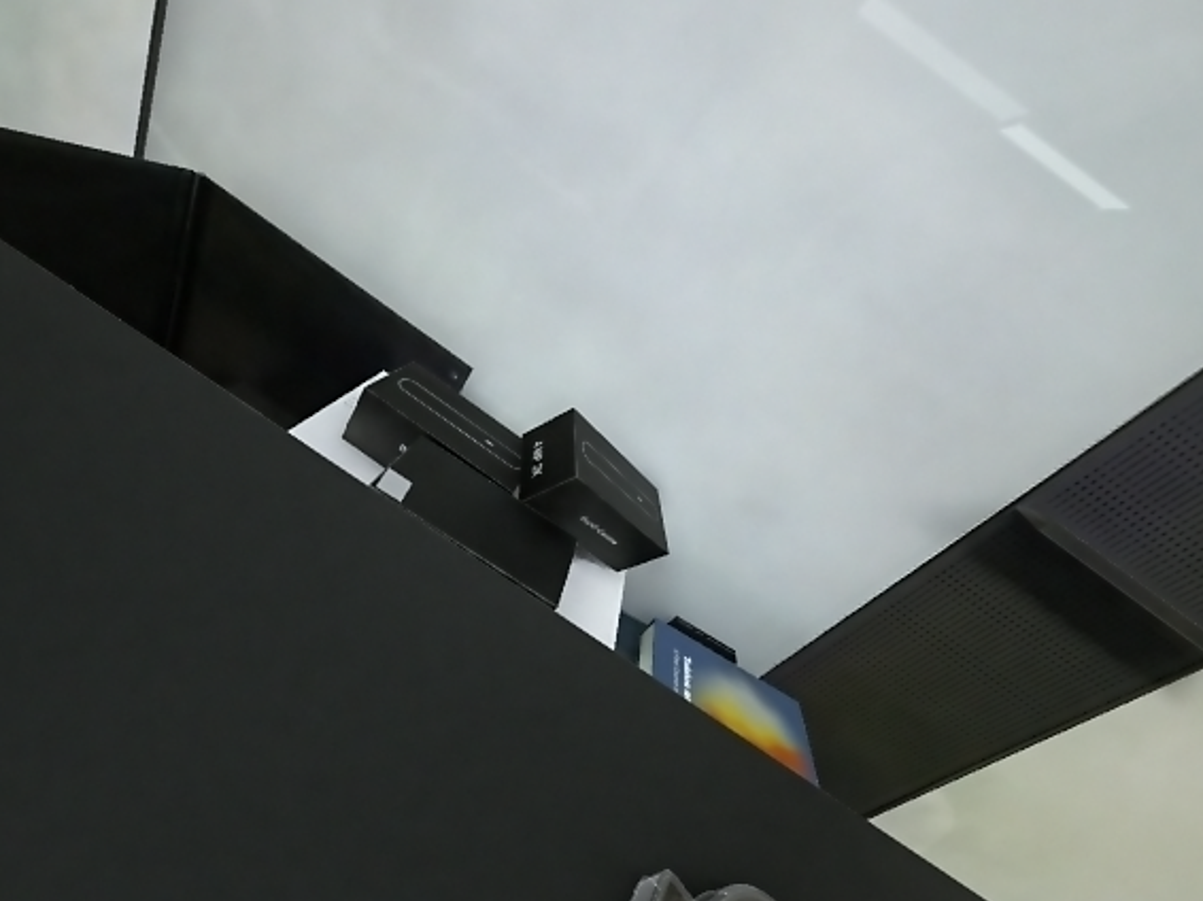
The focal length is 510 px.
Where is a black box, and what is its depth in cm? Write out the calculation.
Position in the image: (449, 428)
Edges: (363, 389), (512, 493)
Size in pixels = √((512 − 363)² + (493 − 389)²) = 182 px
Physical size ≈ 19.2 cm
Depth = focal length × physical size ÷ size in pixels = 510 × 19.2 ÷ 182 = 53.8 cm
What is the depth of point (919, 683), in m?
0.719
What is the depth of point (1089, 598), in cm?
61.4
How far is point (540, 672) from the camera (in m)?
0.246
